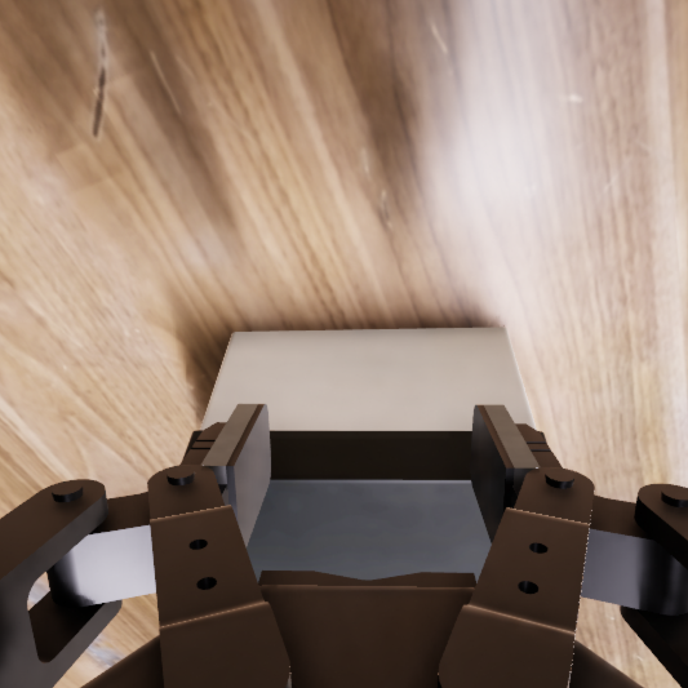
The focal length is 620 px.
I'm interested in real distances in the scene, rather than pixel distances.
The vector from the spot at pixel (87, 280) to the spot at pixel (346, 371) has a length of 106mm.
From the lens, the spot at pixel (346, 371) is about 225mm away.
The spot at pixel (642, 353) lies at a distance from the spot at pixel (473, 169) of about 106mm.
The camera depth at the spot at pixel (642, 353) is 250mm.
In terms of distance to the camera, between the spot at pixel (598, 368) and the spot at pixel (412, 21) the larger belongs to the spot at pixel (598, 368).
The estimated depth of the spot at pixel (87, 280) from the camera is 241mm.
